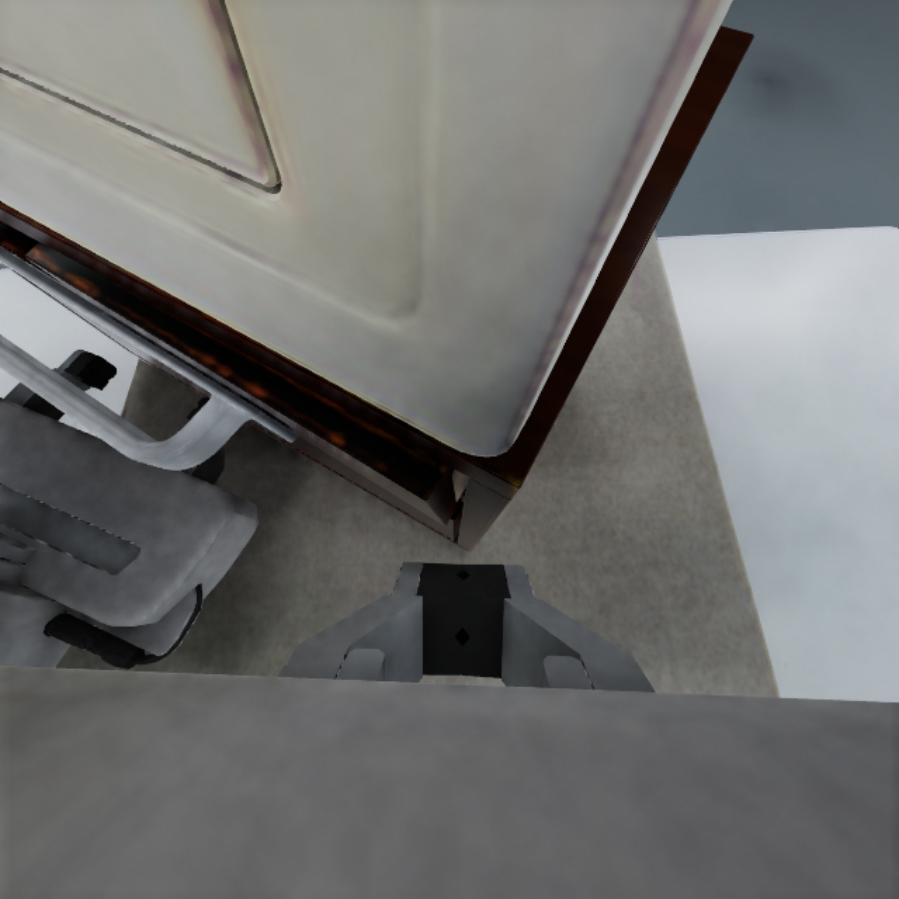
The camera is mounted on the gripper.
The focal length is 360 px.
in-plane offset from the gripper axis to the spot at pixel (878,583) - Right by 14.2 inches; down by 4.5 inches
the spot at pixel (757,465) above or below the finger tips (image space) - Above
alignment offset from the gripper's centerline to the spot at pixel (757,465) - Right by 11.2 inches; down by 0.8 inches
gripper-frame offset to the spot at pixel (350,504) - Left by 3.5 inches; down by 1.5 inches; forward by 7.2 inches
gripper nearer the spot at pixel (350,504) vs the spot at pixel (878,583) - The spot at pixel (350,504)
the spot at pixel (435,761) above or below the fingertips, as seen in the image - Below
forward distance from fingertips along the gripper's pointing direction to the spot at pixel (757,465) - 10.5 inches
